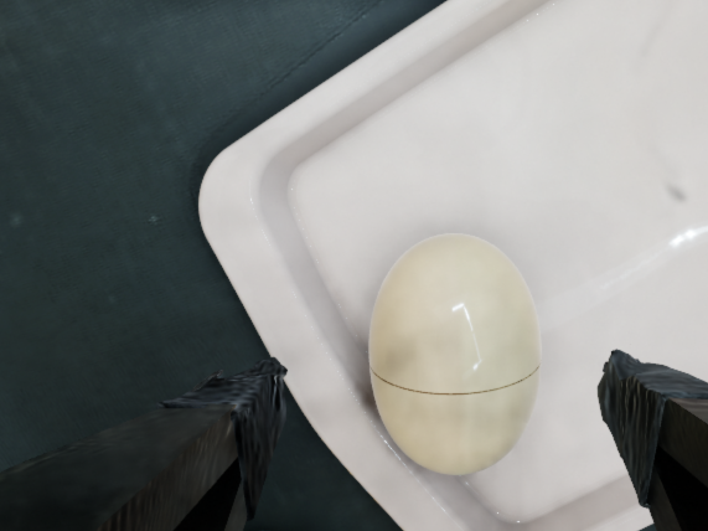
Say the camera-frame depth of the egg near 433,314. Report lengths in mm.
I'd say 160 mm.
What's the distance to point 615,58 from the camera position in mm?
I'd say 181 mm.
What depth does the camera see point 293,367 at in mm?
About 198 mm.
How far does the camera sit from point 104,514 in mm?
Roughly 82 mm from the viewpoint.
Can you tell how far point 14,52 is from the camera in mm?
The depth is 198 mm.
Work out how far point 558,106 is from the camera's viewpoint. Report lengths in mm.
Maybe 185 mm.
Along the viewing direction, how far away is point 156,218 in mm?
Depth: 205 mm.
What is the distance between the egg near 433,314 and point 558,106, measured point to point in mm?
Estimated: 66 mm.
